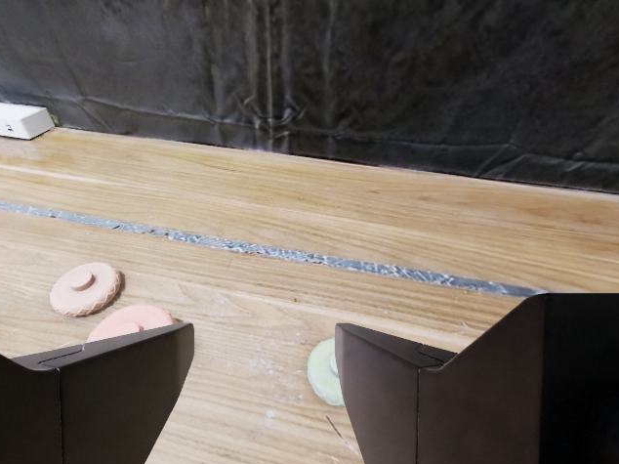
What's the left/right, up/down, in/out move that gets the jaws onto the point at (292, 245), in meters? Just the number. Count right and up and forward as positive.
0.013, 0.001, 0.354
Give the along-axis distance from the fingertip plane to the point at (192, 274). Report lengths in meters. Just the number.
0.315
Is the point at (20, 308) located on the left relative to the gripper in this image?
Yes.
